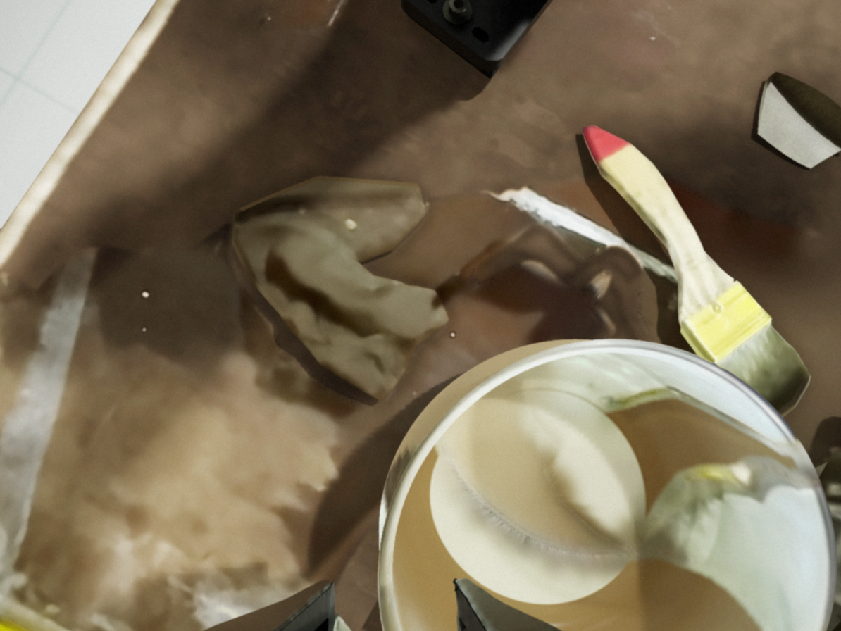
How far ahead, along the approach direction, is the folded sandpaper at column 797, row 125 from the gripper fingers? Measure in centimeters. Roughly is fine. about 11cm
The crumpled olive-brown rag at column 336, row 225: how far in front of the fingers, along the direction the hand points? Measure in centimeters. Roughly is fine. about 9cm
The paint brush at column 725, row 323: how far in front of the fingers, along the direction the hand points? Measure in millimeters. about 93mm
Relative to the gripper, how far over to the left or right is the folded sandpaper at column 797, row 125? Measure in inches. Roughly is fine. 9in to the right
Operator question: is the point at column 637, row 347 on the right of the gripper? yes
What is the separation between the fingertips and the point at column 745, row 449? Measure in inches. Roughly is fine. about 7in
